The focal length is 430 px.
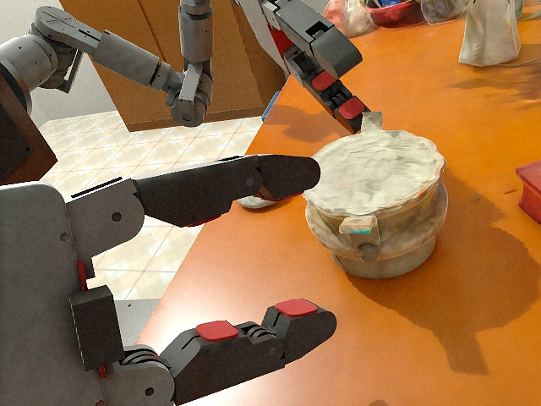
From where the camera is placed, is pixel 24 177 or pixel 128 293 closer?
pixel 24 177

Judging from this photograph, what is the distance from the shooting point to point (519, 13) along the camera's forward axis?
3.113ft

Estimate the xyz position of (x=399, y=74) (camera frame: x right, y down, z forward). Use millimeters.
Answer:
(275, -275, 920)

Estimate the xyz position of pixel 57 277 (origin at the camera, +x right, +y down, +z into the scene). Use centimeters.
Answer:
(-12.6, 4.4, 25.5)

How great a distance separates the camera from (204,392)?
310mm

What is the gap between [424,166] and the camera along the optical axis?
1.531 feet

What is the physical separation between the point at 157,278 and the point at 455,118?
1.493 m

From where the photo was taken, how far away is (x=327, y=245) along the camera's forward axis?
48.7cm

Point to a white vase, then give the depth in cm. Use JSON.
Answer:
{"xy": [492, 20], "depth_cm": 79.6}

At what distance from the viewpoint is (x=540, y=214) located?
49.0 cm

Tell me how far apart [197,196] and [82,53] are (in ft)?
2.590

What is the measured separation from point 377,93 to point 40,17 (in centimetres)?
69.0

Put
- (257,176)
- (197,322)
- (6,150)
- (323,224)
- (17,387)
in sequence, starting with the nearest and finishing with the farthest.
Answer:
(17,387) < (257,176) < (323,224) < (197,322) < (6,150)

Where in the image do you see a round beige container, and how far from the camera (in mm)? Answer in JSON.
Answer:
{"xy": [361, 212], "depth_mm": 429}

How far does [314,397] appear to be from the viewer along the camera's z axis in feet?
1.352

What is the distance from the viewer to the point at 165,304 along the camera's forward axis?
569mm

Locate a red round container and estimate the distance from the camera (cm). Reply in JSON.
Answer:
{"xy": [383, 18], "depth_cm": 114.0}

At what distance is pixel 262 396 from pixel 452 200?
348mm

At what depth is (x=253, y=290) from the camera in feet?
1.784

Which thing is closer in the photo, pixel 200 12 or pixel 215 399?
pixel 215 399
